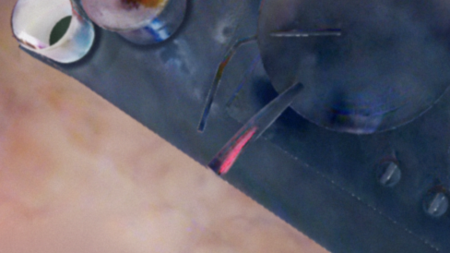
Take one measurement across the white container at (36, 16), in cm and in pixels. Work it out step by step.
Actual size ≈ 11.7 cm
Opposite edges: (29, 49), (75, 3)
Size in pixels = √((75 - 29)² + (49 - 3)²) = 65 px
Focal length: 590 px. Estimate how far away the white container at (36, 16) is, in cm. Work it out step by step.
Distance from the camera = focal length · actual size / size in pixels = 590 · 11.7 / 65 = 106.2 cm
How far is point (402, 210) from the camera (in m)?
1.028
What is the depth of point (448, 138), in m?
1.026
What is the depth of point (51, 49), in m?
1.067
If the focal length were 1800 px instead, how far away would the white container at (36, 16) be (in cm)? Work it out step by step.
Distance from the camera = focal length · actual size / size in pixels = 1800 · 11.7 / 65 = 324.0 cm
